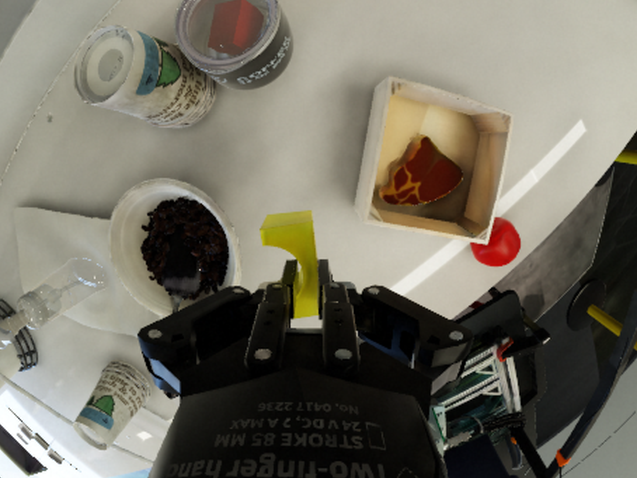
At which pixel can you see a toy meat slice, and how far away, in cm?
(434, 174), 30.7 cm

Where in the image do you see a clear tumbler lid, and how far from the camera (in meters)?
(191, 27), 0.179 meters

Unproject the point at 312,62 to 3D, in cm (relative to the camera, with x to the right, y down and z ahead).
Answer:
(-0.6, -18.3, 28.8)

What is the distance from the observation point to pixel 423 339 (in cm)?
10.7

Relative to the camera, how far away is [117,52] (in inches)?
6.37

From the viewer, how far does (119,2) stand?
0.832 ft

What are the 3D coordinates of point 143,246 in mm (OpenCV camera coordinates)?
(-201, 11, 323)

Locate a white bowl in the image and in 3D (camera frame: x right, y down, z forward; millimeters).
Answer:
(128,230), at (-210, -6, 302)

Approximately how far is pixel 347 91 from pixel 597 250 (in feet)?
6.08

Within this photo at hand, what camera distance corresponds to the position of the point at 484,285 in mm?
367

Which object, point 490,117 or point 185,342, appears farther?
point 490,117

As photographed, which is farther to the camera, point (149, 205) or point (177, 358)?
point (149, 205)

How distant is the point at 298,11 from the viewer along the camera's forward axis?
0.27 meters

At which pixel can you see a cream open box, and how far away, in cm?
(453, 216), 33.4 cm

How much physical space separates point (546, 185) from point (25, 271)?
0.78 meters

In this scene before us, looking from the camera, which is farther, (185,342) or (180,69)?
(180,69)

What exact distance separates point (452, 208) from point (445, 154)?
61 mm

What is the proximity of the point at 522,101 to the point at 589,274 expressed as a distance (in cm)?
172.0

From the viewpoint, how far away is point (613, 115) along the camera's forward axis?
11.53 inches

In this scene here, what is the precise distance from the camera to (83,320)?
1.224ft

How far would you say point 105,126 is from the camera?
0.997ft
